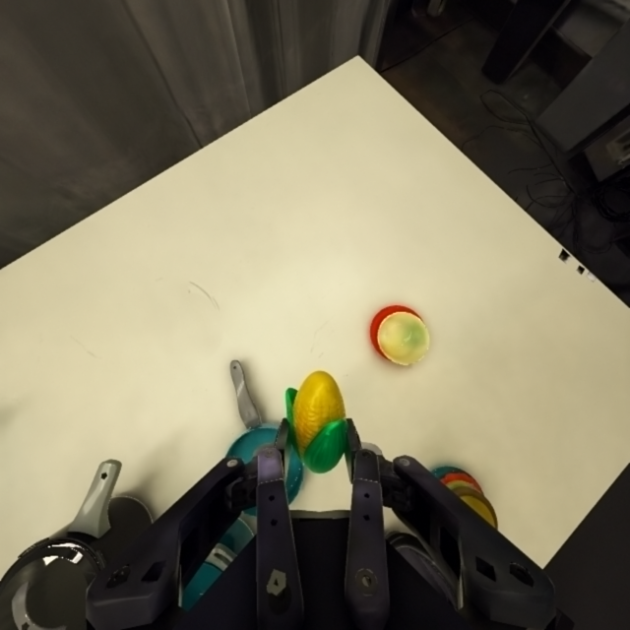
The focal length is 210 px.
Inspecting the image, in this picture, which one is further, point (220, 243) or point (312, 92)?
point (312, 92)

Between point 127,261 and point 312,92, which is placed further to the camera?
point 312,92

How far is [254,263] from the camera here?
383 millimetres

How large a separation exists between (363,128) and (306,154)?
0.456 ft

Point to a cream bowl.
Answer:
(394,341)

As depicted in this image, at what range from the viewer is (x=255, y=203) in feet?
1.333

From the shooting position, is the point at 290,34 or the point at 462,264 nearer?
the point at 462,264

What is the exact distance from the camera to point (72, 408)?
1.085 feet

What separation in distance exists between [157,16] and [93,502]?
768mm

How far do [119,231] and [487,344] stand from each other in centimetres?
69.5

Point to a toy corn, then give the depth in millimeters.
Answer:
[313,405], 136 millimeters

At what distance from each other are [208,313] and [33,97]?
18.03 inches

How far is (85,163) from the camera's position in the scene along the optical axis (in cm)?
45.0

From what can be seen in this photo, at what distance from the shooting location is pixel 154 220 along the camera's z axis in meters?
0.394

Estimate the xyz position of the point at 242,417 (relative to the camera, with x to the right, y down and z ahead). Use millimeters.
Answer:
(-108, 154, 314)

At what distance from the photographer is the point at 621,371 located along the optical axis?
364mm

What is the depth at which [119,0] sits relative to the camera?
361mm

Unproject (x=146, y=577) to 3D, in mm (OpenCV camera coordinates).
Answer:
(-51, 79, 63)

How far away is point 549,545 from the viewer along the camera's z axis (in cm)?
31.3
